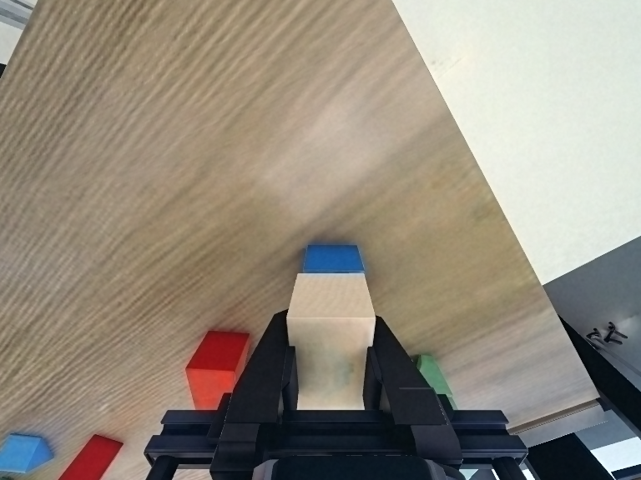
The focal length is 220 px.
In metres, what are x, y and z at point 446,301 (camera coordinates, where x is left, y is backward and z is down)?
(-0.083, -0.144, 0.040)

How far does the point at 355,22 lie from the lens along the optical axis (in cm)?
8.9

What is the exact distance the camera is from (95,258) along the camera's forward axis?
0.14m

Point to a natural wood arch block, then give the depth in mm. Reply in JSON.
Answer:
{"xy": [325, 367], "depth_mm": 82}

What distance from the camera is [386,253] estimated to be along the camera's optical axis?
5.15 inches

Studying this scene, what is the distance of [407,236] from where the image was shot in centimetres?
12.6

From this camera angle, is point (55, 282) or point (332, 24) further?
point (55, 282)

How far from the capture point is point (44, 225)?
12.7 centimetres

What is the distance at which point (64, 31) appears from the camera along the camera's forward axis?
9.2cm

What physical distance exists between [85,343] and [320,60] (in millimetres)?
246

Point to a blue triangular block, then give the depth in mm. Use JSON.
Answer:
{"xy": [12, 457], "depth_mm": 209}

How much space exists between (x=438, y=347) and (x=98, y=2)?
259mm

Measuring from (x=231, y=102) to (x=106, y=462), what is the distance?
0.33 m

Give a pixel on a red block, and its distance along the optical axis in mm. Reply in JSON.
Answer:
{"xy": [93, 466], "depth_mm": 198}

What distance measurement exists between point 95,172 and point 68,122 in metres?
0.02

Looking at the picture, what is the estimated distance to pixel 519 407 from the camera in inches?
7.36

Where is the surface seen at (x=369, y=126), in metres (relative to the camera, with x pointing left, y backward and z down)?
(-0.023, -0.104, -0.054)

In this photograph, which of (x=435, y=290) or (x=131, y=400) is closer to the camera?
(x=435, y=290)

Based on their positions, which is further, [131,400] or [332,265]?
[131,400]

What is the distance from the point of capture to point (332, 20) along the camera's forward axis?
8.9 cm
